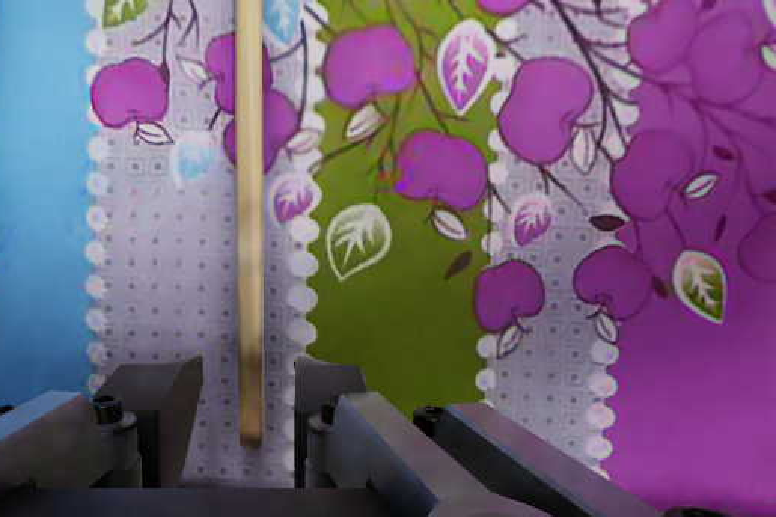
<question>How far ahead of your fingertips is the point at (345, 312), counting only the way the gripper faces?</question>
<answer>About 1.0 cm.</answer>
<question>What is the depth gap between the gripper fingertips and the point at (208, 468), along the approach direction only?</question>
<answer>About 1.0 cm.</answer>
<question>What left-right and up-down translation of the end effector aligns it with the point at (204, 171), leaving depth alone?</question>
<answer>Left by 1.3 cm, up by 5.0 cm.</answer>
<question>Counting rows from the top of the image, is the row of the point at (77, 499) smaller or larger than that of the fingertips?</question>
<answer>Larger.</answer>
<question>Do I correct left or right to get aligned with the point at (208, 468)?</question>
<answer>Left.</answer>
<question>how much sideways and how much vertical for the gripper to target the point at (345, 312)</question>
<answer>Right by 2.4 cm, up by 1.3 cm.</answer>
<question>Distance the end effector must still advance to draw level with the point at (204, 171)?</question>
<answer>About 1.1 cm.</answer>
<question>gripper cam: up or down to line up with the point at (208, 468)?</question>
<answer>Down.</answer>
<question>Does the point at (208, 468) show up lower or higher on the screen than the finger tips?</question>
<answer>Lower.</answer>
